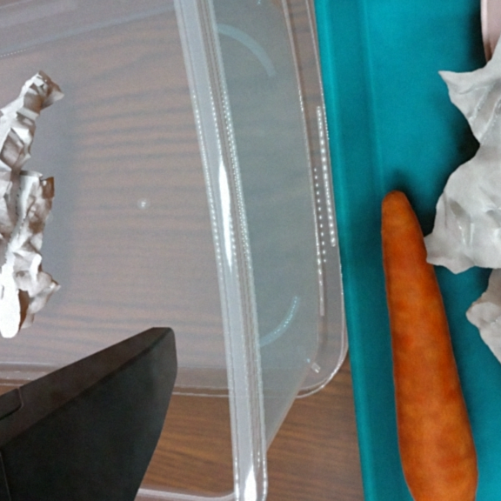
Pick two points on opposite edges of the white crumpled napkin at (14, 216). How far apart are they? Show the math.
Real size ≈ 11.2 cm
Endpoints: (12, 337), (18, 96)
Size in pixels = √((18 - 12)² + (337 - 96)²) = 241 px
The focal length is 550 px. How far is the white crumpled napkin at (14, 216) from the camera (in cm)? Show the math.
Depth = focal length × real size / size in pixels = 550 × 11.2 / 241 = 25.6 cm
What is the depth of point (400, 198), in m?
0.208
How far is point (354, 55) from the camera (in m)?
0.213
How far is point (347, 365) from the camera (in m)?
0.247
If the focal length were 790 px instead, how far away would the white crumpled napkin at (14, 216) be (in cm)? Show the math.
Depth = focal length × real size / size in pixels = 790 × 11.2 / 241 = 36.7 cm
